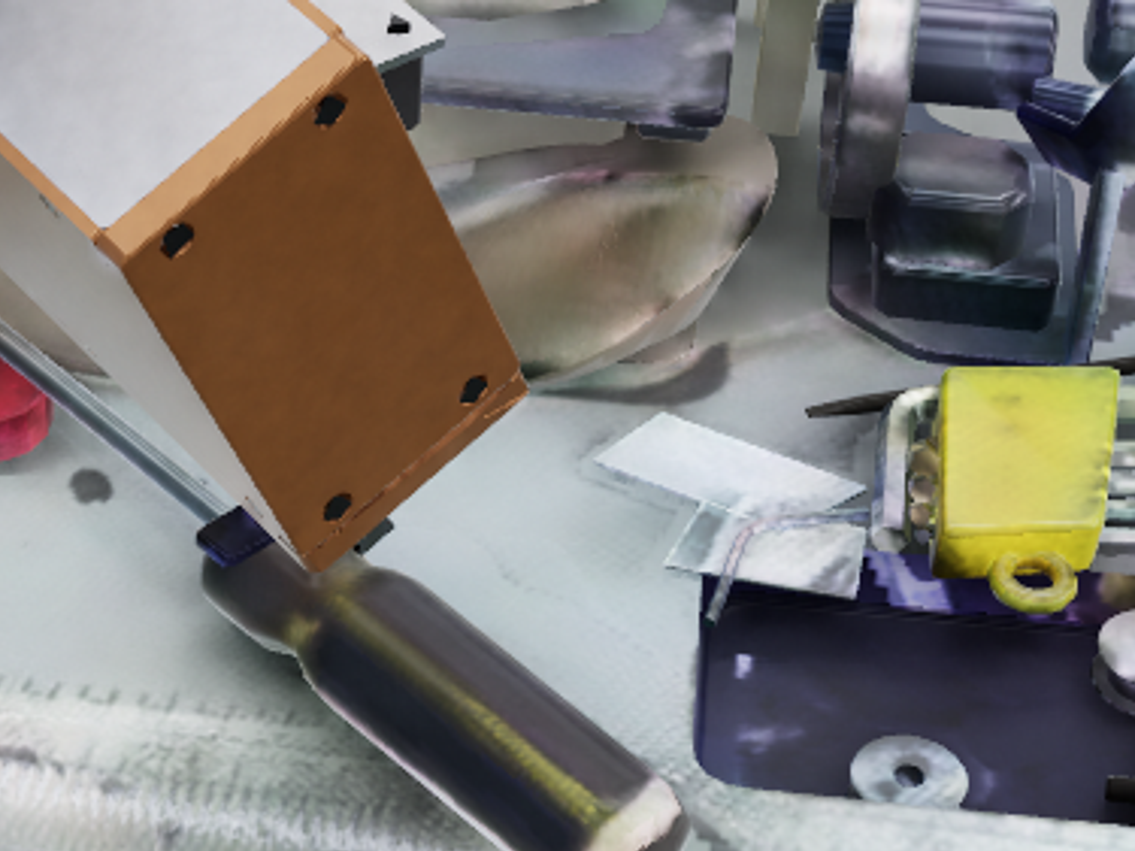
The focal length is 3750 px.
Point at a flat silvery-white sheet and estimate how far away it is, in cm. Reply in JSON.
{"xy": [688, 455], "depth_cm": 75.5}
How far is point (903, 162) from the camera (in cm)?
77.2
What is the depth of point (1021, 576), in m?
0.74
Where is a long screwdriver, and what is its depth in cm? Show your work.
Position in the image: (479, 704)
Opposite edges: (398, 763), (496, 645)
Apparent span = √((496 - 398)² + (763 - 645)²) = 153 px
Actual span ≈ 2.8 cm
Distance = focal length × actual span / apparent span = 3750 × 2.8 / 153 = 68.6 cm
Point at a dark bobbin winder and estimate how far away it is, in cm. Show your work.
Position in the image: (982, 228)
Opposite edges: (817, 183), (1134, 183)
Apparent span = 1134 - 817 = 317 px
Actual span ≈ 6.5 cm
Distance = focal length × actual span / apparent span = 3750 × 6.5 / 317 = 76.9 cm
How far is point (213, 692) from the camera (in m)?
0.71
